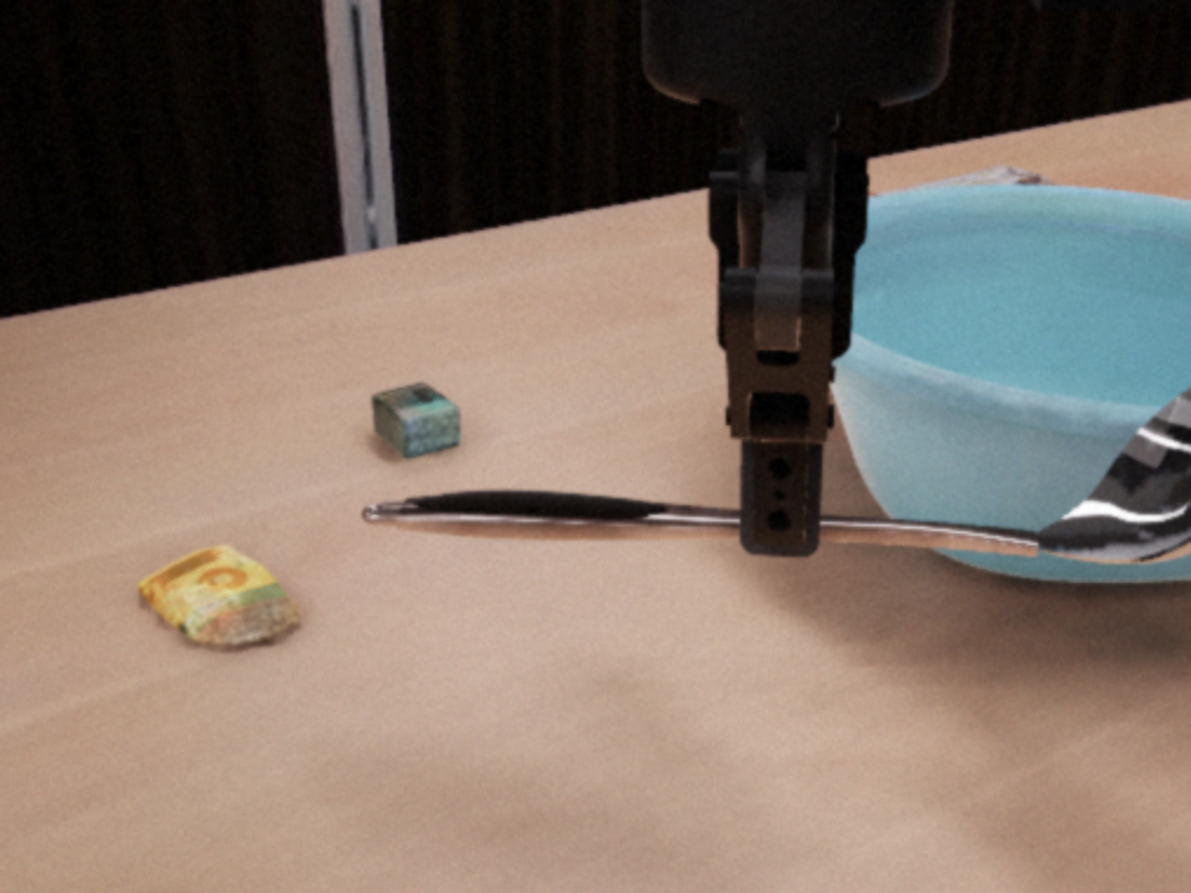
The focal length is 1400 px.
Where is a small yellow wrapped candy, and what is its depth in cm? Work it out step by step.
Location: (243, 602)
Edges: (185, 635), (258, 563)
Span in pixels = sqrt((258 - 185)^2 + (635 - 563)^2) = 103 px
Physical span ≈ 3.7 cm
Distance = focal length * physical span / span in pixels = 1400 * 3.7 / 103 = 50.3 cm
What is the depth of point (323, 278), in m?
0.79
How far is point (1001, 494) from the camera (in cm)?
48.9
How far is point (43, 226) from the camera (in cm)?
106.8
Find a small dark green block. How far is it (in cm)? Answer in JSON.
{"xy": [424, 417], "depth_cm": 59.4}
